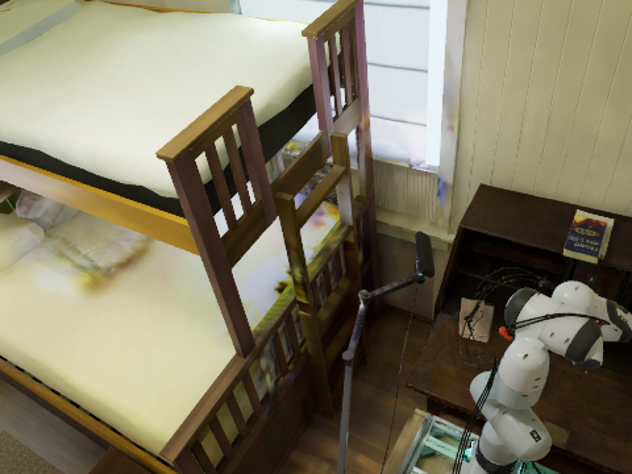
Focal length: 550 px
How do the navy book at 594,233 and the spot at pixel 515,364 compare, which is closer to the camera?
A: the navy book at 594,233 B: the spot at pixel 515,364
B
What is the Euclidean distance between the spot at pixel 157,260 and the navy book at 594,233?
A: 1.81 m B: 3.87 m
A
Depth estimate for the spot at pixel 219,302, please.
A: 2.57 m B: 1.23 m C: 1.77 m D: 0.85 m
C
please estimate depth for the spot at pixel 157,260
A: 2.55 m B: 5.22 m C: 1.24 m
A
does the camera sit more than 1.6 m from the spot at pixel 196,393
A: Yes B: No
A
